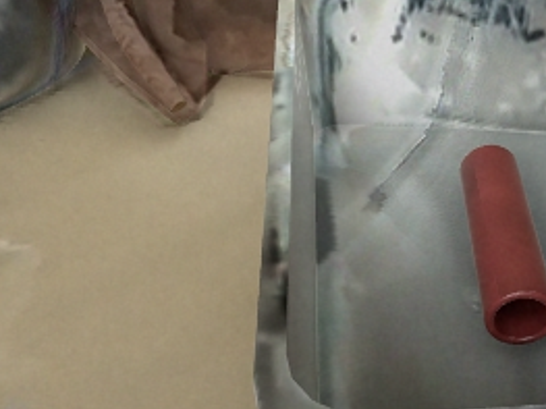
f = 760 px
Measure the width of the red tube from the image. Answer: 17 millimeters
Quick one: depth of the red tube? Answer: 189 millimeters
